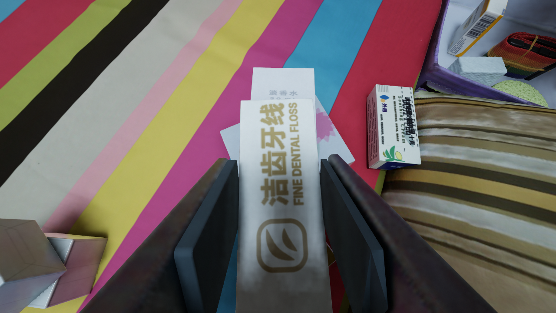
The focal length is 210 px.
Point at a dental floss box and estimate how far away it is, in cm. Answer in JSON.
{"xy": [276, 231], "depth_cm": 7.2}
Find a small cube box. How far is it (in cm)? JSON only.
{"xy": [81, 256], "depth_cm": 15.0}
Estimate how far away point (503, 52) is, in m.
0.311
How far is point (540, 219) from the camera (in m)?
0.122
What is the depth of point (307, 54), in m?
0.233
